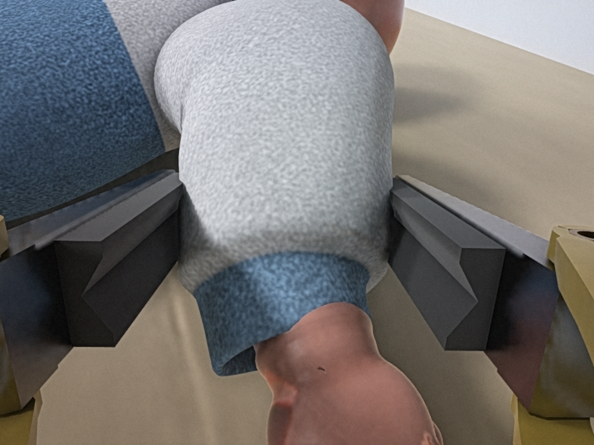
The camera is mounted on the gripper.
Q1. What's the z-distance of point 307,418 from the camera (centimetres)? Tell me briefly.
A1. The depth is 7.3 cm.

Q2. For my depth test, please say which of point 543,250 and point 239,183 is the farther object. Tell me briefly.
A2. Point 239,183, it's more distant.

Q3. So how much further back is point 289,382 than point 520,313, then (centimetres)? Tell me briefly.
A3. The gap is 2.4 cm.

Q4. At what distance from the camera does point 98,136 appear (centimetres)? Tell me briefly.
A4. It's 14.5 cm away.

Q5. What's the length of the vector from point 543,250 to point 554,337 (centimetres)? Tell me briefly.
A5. Around 1.4 cm, point to point.

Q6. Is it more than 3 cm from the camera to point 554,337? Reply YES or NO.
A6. YES

